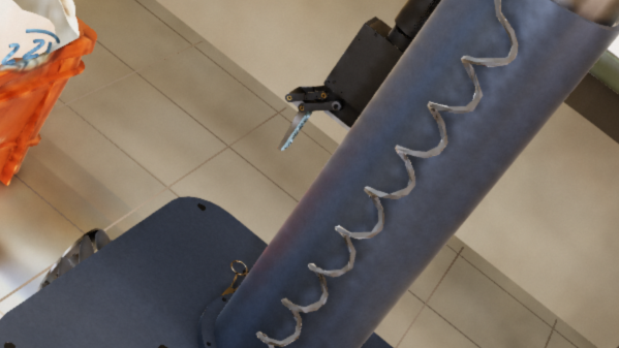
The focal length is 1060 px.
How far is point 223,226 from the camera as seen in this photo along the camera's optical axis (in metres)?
1.457

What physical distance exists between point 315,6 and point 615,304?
0.911 metres

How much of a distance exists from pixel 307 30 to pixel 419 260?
1.317 m

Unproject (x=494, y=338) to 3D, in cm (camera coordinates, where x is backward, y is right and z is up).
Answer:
(-216.1, 37.1, -33.0)

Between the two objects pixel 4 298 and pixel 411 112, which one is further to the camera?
pixel 4 298

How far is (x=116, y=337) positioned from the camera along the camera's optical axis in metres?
1.189

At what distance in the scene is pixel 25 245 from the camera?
164.0cm

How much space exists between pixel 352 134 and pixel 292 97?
7.83 inches

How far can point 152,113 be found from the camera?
2119mm

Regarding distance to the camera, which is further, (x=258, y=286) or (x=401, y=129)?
(x=258, y=286)

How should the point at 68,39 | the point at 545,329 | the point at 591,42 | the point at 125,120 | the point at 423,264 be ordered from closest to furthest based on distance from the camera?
the point at 591,42 < the point at 423,264 < the point at 68,39 < the point at 125,120 < the point at 545,329

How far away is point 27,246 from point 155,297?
44.8cm

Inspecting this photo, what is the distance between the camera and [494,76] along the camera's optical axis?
3.269ft

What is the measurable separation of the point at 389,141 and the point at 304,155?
4.108ft

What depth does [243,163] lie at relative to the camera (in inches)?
84.90

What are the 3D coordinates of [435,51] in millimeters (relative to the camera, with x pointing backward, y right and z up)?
(-1026, 121, 118)

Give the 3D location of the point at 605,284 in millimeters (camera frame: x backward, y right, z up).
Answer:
(-2302, 629, -235)

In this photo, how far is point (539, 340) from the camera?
2.249 metres

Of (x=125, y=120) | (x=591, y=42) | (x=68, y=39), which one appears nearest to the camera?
(x=591, y=42)

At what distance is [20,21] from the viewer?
143.5cm

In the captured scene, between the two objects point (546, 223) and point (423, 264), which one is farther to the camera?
point (546, 223)

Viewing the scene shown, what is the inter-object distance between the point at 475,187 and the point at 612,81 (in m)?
0.310

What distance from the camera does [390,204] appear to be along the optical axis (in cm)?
108.0
